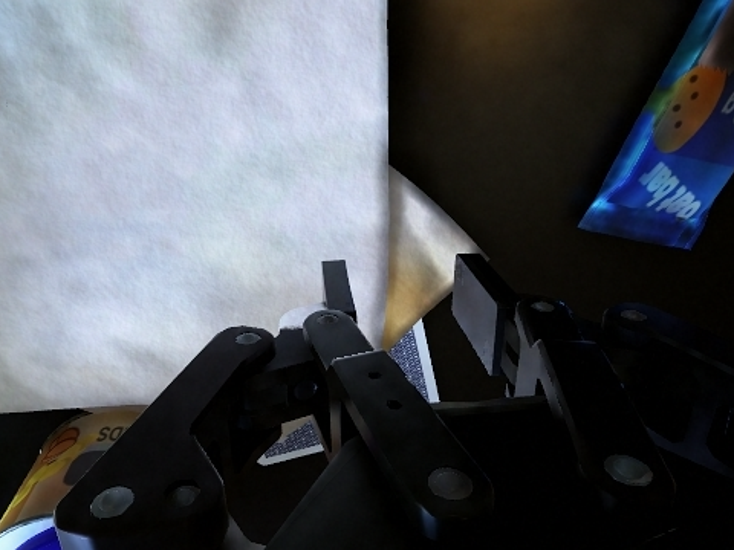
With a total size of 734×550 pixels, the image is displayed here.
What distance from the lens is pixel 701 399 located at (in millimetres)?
115

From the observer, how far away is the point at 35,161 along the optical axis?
18.1 cm

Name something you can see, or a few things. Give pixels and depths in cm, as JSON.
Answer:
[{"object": "blue snack packet", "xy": [672, 181], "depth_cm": 20.5}, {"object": "napkin", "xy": [416, 245], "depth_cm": 21.6}]

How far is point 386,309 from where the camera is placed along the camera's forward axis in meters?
0.225

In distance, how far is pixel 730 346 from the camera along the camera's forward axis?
0.384ft

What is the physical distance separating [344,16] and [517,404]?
0.135m

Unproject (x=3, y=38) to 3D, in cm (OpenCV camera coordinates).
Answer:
(-11.6, -7.5, 16.5)

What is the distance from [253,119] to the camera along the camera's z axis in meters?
0.185

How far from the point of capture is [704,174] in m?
0.205

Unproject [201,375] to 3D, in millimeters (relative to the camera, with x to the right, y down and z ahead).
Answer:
(-33, 20, 105)

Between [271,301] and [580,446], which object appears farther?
[271,301]

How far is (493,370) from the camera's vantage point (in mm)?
147

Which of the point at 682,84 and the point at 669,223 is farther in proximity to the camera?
the point at 669,223

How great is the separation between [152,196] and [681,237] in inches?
7.82

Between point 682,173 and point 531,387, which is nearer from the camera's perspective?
point 531,387

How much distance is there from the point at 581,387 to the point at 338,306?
0.201 feet

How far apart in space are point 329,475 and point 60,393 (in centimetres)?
17.6

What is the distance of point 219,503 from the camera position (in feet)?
0.254
